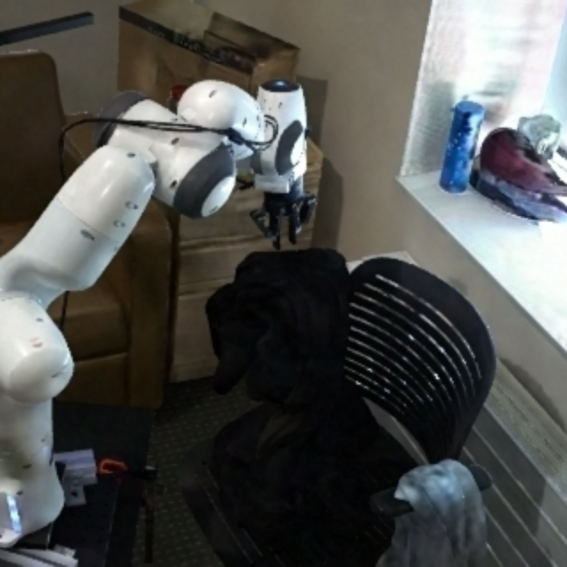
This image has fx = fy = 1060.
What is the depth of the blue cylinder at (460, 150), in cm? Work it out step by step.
Real size ≈ 22.9 cm
Edge pixels: (454, 193), (468, 101)
Apparent size = √((468 − 454)² + (193 − 101)²) = 93 px
Distance = focal length × real size ÷ apparent size = 1060 × 22.9 ÷ 93 = 261.0 cm
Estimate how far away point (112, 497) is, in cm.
173.5
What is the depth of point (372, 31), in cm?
268.9
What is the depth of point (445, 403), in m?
2.03
